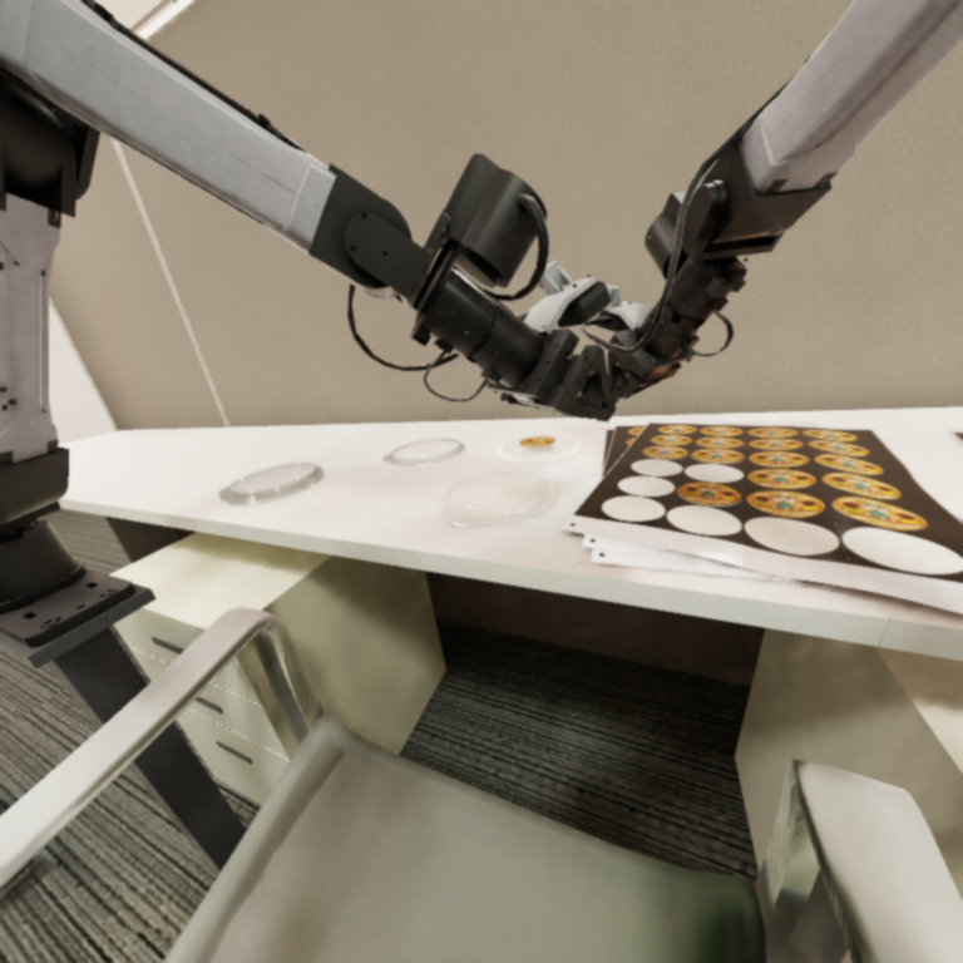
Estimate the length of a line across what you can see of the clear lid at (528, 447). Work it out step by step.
True size: about 14.4 cm
Endpoints: (499, 447), (580, 447)
Apparent size = 580 - 499 = 81 px
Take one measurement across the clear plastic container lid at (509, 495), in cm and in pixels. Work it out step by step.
True size: about 15.2 cm
Endpoints: (441, 504), (555, 490)
Apparent size = sqrt((555 - 441)^2 + (504 - 490)^2) = 115 px
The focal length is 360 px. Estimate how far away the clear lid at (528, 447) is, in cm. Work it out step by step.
Distance from the camera = focal length * true size / apparent size = 360 * 14.4 / 81 = 64.0 cm
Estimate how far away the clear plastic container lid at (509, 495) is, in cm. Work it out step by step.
Distance from the camera = focal length * true size / apparent size = 360 * 15.2 / 115 = 47.6 cm
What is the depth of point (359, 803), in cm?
42.2
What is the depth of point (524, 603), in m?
1.115
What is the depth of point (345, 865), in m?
0.373
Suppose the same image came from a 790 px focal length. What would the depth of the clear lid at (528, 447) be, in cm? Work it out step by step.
Distance from the camera = focal length * true size / apparent size = 790 * 14.4 / 81 = 140.4 cm
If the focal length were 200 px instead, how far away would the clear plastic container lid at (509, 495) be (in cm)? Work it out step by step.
Distance from the camera = focal length * true size / apparent size = 200 * 15.2 / 115 = 26.4 cm
